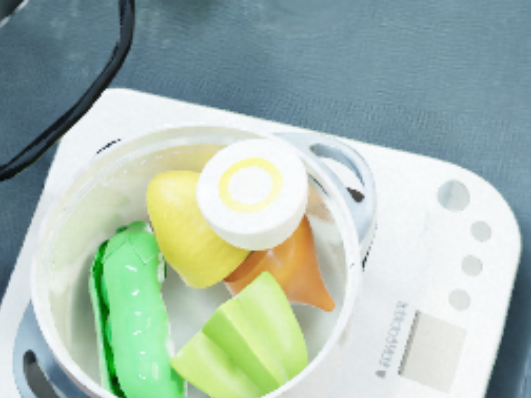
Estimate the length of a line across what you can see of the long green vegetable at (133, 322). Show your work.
Actual span ≈ 2.1 cm
Edges: (111, 326), (168, 316)
Apparent span = √((168 − 111)² + (326 − 316)²) = 58 px
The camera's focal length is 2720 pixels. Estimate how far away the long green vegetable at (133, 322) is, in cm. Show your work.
Depth = focal length × actual span / apparent span = 2720 × 2.1 / 58 = 98.5 cm
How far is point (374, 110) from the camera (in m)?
1.077
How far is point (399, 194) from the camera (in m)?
1.023
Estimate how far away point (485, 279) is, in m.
1.016
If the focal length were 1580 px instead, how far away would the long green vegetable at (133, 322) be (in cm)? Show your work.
Depth = focal length × actual span / apparent span = 1580 × 2.1 / 58 = 57.2 cm
